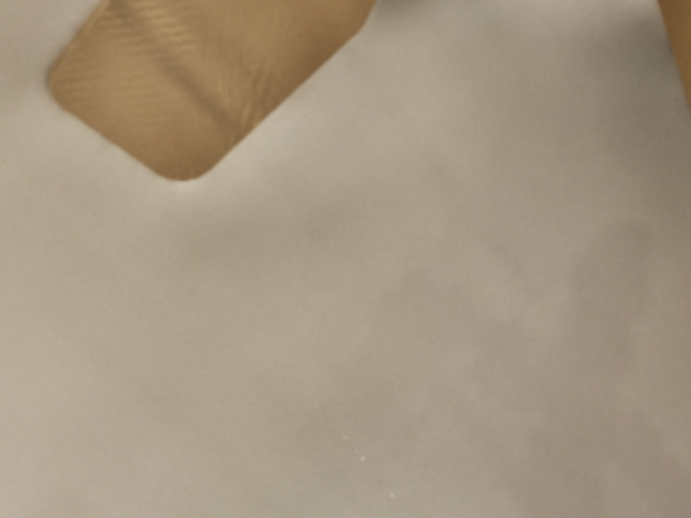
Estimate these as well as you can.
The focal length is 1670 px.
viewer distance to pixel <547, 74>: 3.5 inches.
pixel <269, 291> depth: 3.3 inches.
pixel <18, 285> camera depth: 3.2 inches.
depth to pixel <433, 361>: 3.2 inches.
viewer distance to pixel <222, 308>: 3.2 inches.
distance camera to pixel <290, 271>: 3.3 inches.
